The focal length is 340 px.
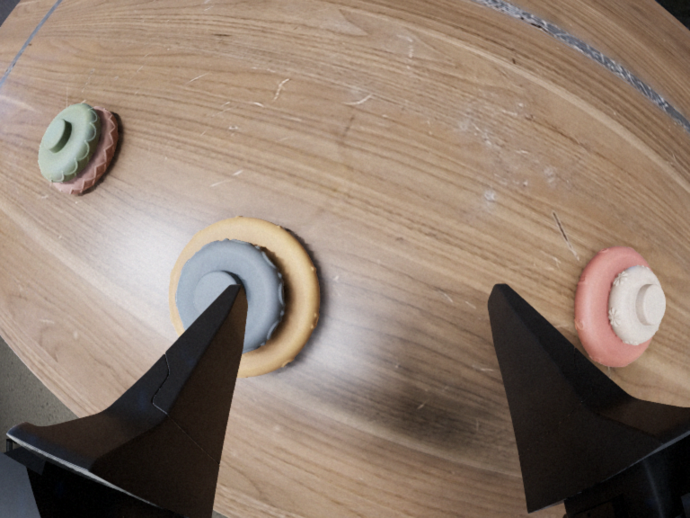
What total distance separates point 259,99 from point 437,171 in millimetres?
133

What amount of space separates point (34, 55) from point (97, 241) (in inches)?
12.90

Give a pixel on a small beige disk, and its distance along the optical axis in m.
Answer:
[644, 297], 0.148 m

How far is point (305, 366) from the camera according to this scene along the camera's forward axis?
7.56 inches

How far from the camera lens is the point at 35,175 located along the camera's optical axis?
0.711 feet

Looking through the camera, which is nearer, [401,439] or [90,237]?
[401,439]

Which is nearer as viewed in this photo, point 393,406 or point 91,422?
point 91,422

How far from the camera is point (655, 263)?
7.59 inches

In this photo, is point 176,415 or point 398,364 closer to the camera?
point 176,415

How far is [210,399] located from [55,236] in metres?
0.249

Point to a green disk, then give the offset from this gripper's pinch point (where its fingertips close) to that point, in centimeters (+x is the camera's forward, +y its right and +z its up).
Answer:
(74,133), offset (7.3, -20.8, 10.5)

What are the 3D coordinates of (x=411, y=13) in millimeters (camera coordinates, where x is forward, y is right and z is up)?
(224, 54, 203)

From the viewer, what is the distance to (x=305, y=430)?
0.187 m

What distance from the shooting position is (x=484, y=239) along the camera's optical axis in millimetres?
199

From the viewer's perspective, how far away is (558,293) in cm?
19.3

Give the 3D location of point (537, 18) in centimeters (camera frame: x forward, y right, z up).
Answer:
(22.4, 18.1, 22.5)

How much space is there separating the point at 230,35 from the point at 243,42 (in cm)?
1.8

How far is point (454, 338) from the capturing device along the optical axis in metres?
0.192

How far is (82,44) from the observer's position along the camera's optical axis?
0.777ft
